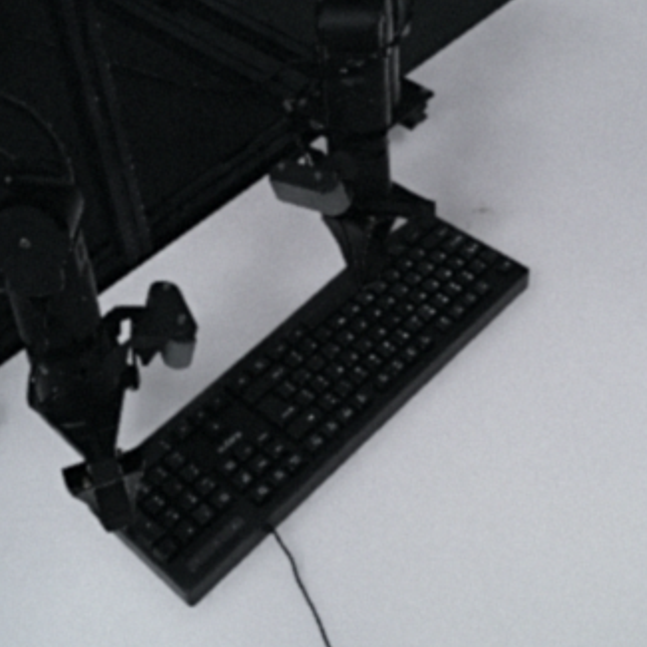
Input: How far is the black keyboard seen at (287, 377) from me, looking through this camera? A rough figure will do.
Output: The camera is 103 cm from the black keyboard seen at (287, 377).
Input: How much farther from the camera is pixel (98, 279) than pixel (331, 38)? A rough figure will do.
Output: Roughly 23 cm.
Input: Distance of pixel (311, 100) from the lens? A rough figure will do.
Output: It's 126 cm away.
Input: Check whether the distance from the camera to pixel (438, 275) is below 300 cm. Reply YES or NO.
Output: YES
